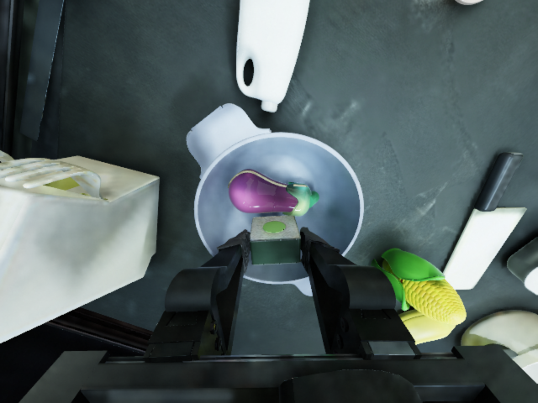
**What would you say the width of the dark green block is?
1: 0.019 metres
2: 0.036 metres**
2

**Depth reading at the white bottle seen at (263, 43)?
1: 0.057 metres
2: 0.117 metres
3: 0.028 metres
4: 0.014 metres**
2

**Which is further off, the white cleaver or the purple eggplant?
1: the white cleaver
2: the purple eggplant**
1

**Of the two, the green husk leaf seen at (398, 262) and the dark green block, which is closest to the camera?
1: the green husk leaf
2: the dark green block**
2

